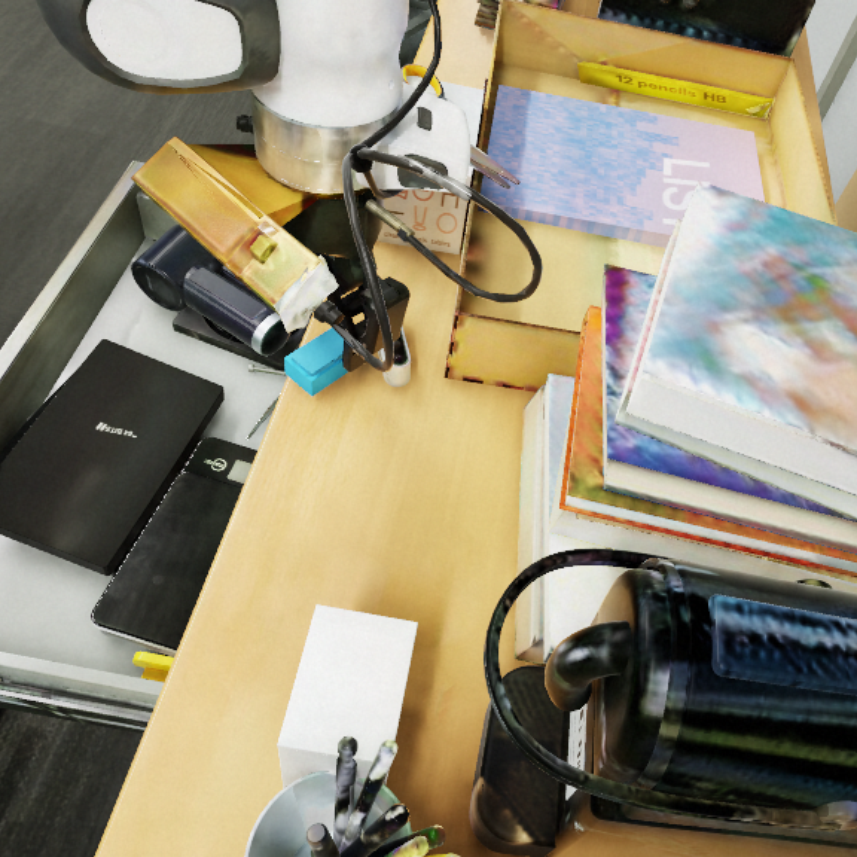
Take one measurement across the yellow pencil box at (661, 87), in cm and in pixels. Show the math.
Physical span ≈ 23.3 cm
Edges: (578, 71), (768, 108)
Span in pixels = √((768 - 578)² + (108 - 71)²) = 194 px
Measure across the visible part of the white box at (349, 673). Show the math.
Physical span ≈ 7.8 cm
Edges: (330, 772), (362, 613)
Span in pixels = √((362 - 330)² + (772 - 613)²) = 162 px
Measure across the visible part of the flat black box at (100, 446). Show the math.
Physical span ≈ 20.3 cm
Edges: (34, 547), (158, 360)
Span in pixels = √((158 - 34)² + (547 - 360)²) = 224 px
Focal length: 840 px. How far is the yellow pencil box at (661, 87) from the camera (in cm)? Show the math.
Depth = focal length · physical span / span in pixels = 840 · 23.3 / 194 = 100.9 cm
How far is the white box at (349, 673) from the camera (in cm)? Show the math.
Depth = focal length · physical span / span in pixels = 840 · 7.8 / 162 = 40.4 cm
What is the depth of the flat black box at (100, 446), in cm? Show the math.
Depth = focal length · physical span / span in pixels = 840 · 20.3 / 224 = 76.1 cm
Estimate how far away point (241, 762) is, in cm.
50.1
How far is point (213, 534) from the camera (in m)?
0.719
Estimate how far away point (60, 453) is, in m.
0.727
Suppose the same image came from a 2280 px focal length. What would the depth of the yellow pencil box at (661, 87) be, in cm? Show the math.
Depth = focal length · physical span / span in pixels = 2280 · 23.3 / 194 = 273.8 cm
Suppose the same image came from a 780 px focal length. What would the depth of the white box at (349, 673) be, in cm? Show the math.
Depth = focal length · physical span / span in pixels = 780 · 7.8 / 162 = 37.6 cm
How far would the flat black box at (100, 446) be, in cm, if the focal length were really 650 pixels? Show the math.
Depth = focal length · physical span / span in pixels = 650 · 20.3 / 224 = 58.9 cm
